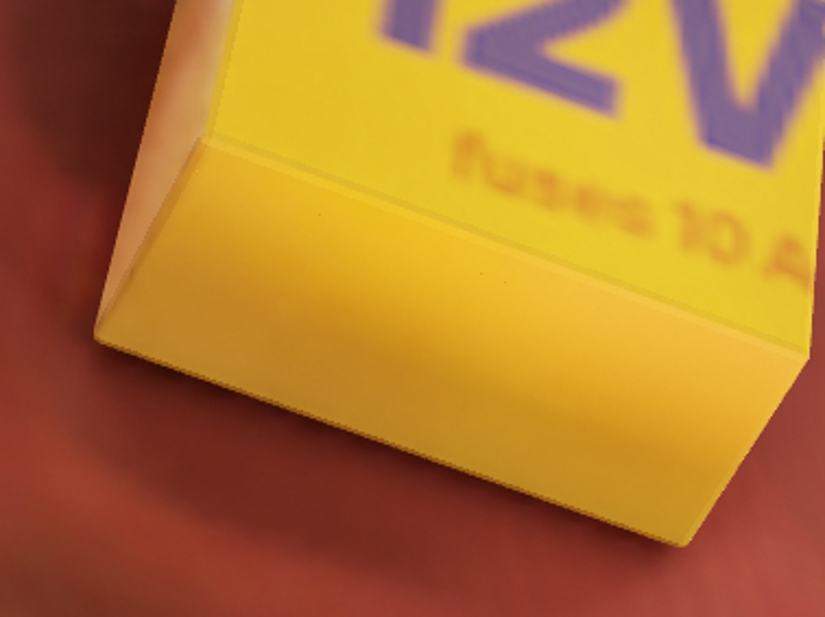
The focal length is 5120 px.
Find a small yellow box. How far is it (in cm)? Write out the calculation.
Location: (444, 275)
Endpoints: (163, 54), (813, 284)
Size in pixels = √((813 − 163)² + (284 − 54)²) = 689 px
Physical size ≈ 6.6 cm
Depth = focal length × physical size / size in pixels = 5120 × 6.6 / 689 = 49.0 cm
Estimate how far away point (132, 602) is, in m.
0.451
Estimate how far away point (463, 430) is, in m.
0.478
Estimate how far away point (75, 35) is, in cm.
50.8
